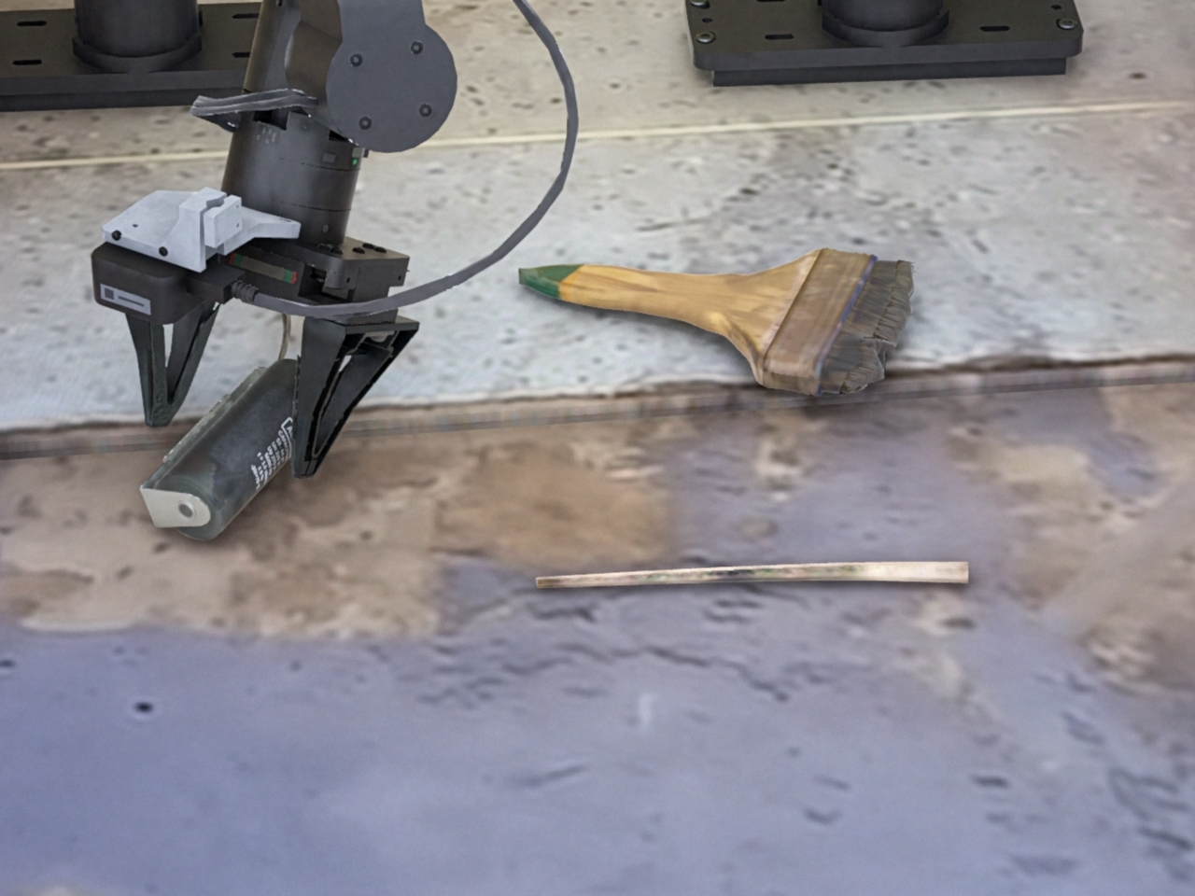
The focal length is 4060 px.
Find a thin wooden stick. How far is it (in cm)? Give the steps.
Location: (839, 573)
Opposite edges: (544, 576), (967, 572)
Size in pixels = √((967 - 544)² + (576 - 572)²) = 423 px
Physical size ≈ 18.0 cm
Depth = focal length · physical size / size in pixels = 4060 · 18.0 / 423 = 172.8 cm
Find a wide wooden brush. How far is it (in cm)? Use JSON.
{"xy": [833, 295], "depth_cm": 186.3}
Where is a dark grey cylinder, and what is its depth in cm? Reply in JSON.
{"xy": [260, 426], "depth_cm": 176.2}
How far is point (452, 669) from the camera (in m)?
1.679
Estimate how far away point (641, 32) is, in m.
2.108
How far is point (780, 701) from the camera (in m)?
1.661
